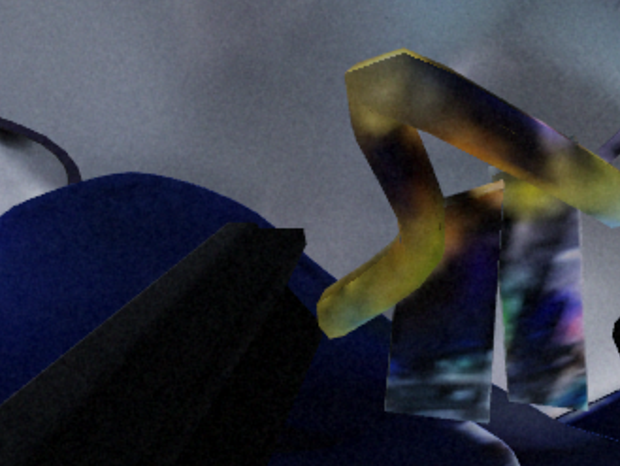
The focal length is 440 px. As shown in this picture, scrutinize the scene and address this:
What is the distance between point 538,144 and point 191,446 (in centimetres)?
5.0

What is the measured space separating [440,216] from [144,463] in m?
0.04

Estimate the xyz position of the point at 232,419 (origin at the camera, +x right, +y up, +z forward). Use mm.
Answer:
(-6, -22, 62)

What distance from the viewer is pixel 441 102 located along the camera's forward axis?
0.04 m

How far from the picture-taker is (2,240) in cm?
15.7

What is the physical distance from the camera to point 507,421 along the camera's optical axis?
17.1 cm

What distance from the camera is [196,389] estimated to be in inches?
1.96

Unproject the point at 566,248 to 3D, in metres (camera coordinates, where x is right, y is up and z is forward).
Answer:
(0.039, -0.002, 0.058)

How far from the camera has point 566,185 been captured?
0.04 metres

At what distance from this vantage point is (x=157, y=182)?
0.12 m

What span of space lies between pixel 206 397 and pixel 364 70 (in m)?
0.04

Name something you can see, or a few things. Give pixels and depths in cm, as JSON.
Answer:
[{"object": "small yellow handled snips", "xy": [440, 317], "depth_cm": 7.3}]

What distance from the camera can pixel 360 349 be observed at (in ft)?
0.52

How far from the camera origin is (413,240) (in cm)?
5.6
